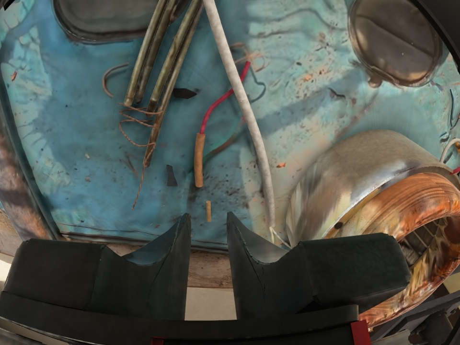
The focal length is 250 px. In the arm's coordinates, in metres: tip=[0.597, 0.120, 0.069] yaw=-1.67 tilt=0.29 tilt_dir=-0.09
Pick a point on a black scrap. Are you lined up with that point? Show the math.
Black scrap: pixel (186, 94)
Going straight down, the gripper lands at: (207, 198)
Error right in the image ≈ -0.009 m
Error up in the image ≈ 0.065 m
Image right, in the arm's axes = (cos(yaw), sin(yaw)) = (cos(-1.67), sin(-1.67)) = (-0.099, -0.995)
Image up, in the arm's axes = (-sin(yaw), cos(yaw)) = (0.995, -0.099)
Move = error right × image right + error up × image up = -0.009 × (-0.099, -0.995) + 0.065 × (0.995, -0.099) = (0.066, 0.003) m
New position = tip + move = (0.597, 0.120) + (0.066, 0.003) = (0.663, 0.123) m
Length of the move = √(0.066² + 0.003²) = 0.066 m
Lined up (within 0.02 m)? 0.066 ≥ 0.02, so no
